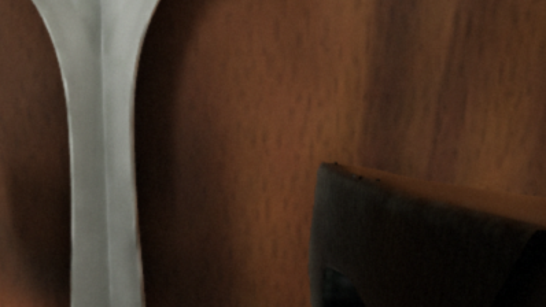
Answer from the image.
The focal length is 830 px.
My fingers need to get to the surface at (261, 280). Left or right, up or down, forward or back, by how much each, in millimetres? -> right by 16, down by 19, forward by 16
